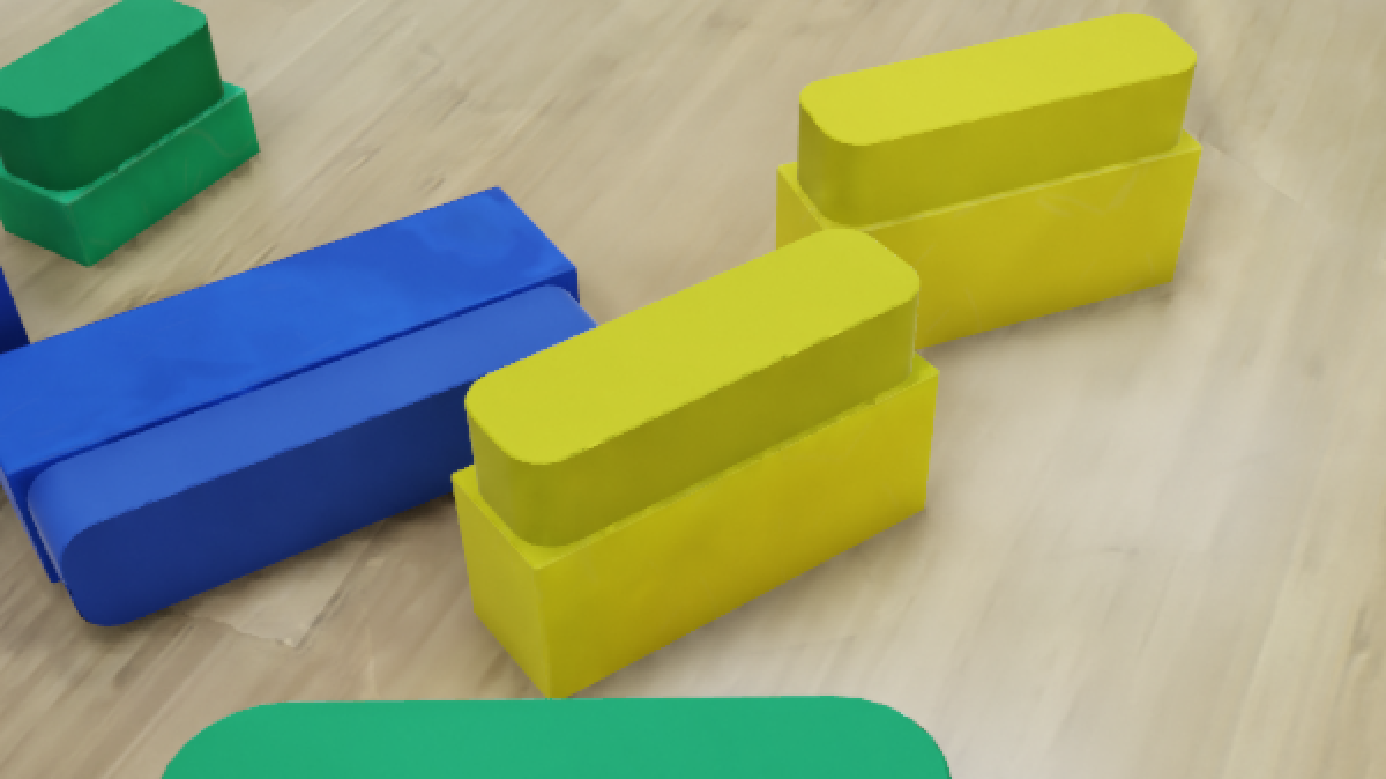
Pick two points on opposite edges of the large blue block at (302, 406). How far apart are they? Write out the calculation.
True size ≈ 12.3 cm
Endpoints: (11, 505), (586, 310)
Size in pixels = √((586 - 11)² + (505 - 310)²) = 607 px
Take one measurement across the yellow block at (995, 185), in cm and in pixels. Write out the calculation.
True size ≈ 10.0 cm
Endpoints: (776, 234), (1198, 141)
Size in pixels = √((1198 - 776)² + (234 - 141)²) = 432 px
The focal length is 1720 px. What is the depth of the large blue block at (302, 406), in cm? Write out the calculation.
Distance = focal length × true size / size in pixels = 1720 × 12.3 / 607 = 34.9 cm
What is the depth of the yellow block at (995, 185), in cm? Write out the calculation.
Distance = focal length × true size / size in pixels = 1720 × 10.0 / 432 = 39.8 cm
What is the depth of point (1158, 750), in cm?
32.7
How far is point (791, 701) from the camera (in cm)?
13.4
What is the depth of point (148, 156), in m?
0.433
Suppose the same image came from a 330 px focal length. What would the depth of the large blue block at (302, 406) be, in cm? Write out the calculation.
Distance = focal length × true size / size in pixels = 330 × 12.3 / 607 = 6.7 cm
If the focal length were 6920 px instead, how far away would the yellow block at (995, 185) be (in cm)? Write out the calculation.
Distance = focal length × true size / size in pixels = 6920 × 10.0 / 432 = 160.2 cm
